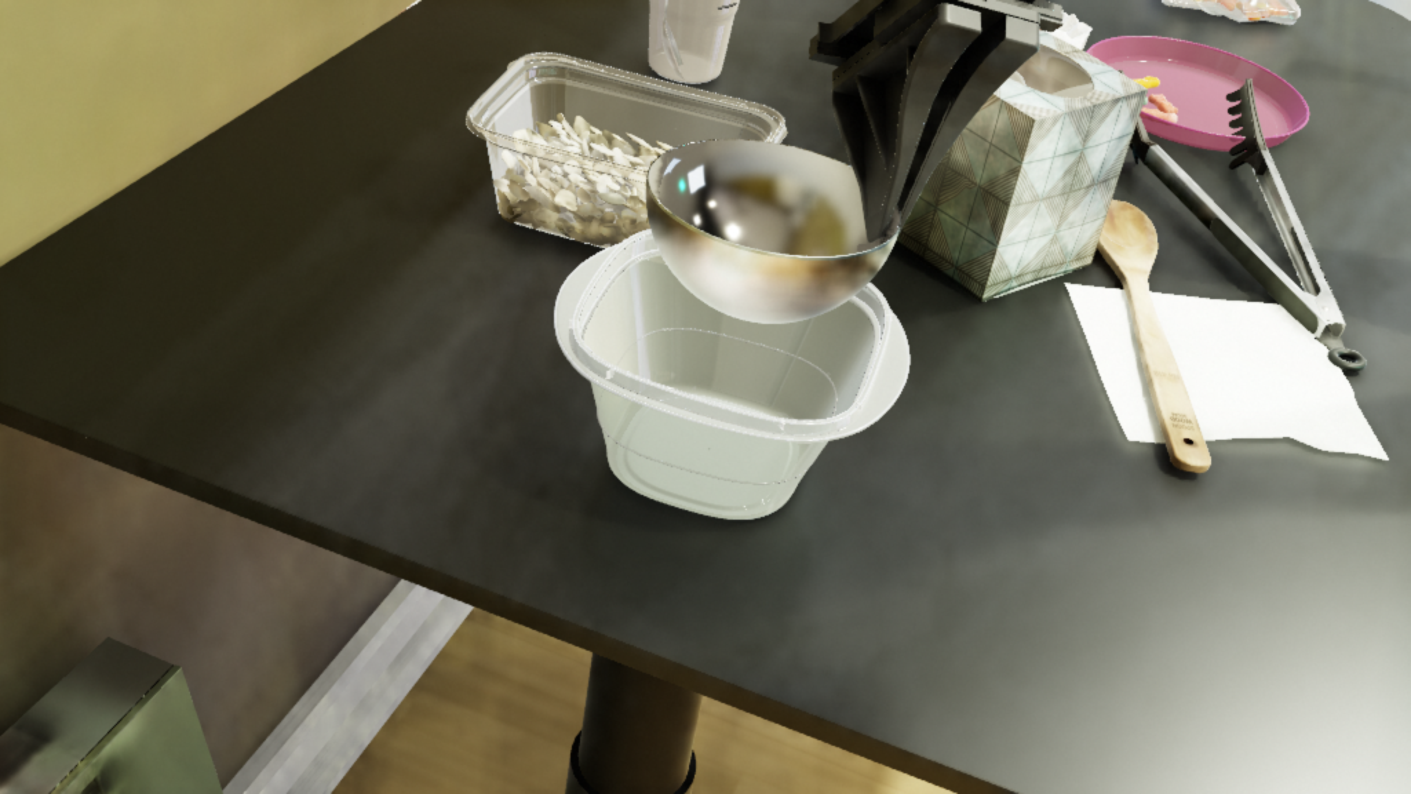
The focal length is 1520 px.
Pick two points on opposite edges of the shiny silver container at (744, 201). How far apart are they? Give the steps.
Actual size ≈ 11.3 cm
Edge pixels: (646, 208), (887, 257)
Size in the image = √((887 − 646)² + (257 − 208)²) = 246 px
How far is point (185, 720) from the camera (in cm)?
108.7
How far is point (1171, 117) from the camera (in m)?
1.228
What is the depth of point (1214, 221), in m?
1.072
